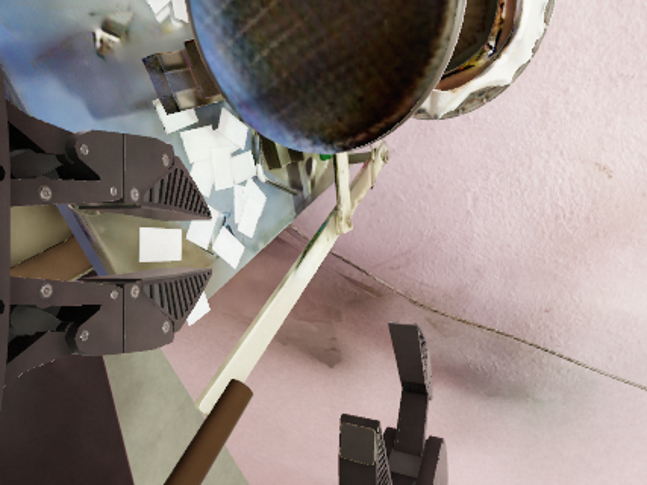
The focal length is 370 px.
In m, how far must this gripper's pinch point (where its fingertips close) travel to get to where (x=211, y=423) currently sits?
0.104

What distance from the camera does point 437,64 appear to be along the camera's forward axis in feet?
0.201

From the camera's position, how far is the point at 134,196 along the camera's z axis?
0.441 ft

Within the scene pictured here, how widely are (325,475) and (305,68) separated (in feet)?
4.542

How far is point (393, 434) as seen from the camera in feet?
1.153

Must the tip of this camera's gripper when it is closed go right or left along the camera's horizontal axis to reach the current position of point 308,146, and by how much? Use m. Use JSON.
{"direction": "right", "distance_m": 0.071}

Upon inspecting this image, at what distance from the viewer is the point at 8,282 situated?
0.071m

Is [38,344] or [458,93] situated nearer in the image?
[38,344]

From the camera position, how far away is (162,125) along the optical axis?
21.2 cm

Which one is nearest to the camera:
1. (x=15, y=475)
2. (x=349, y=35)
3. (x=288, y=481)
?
(x=349, y=35)

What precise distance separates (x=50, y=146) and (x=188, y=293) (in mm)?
91

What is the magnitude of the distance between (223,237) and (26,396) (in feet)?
1.776

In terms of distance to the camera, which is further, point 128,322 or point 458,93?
point 458,93

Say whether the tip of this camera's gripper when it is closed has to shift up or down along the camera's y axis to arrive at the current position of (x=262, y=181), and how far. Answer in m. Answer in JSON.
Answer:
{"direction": "up", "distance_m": 0.048}

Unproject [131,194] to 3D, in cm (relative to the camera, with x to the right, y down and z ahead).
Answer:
(-6.8, -1.7, 13.3)

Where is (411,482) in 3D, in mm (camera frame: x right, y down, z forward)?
(71, 194, 298)

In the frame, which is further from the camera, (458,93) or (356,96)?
(458,93)

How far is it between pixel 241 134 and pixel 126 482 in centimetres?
75.2

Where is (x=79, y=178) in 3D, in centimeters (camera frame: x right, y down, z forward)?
(-7.6, -2.0, 11.8)

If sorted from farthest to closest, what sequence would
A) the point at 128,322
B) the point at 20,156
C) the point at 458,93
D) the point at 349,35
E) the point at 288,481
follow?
the point at 288,481
the point at 458,93
the point at 128,322
the point at 20,156
the point at 349,35

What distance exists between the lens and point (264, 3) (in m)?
0.068

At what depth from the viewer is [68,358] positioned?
618 millimetres

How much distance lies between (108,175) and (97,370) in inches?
26.55

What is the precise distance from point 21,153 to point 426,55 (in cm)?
10.2

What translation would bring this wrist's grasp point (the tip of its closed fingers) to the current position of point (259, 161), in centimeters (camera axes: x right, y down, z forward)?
(2.6, -6.2, 7.9)

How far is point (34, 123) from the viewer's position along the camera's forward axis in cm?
9.8

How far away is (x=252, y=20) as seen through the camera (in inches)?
2.78
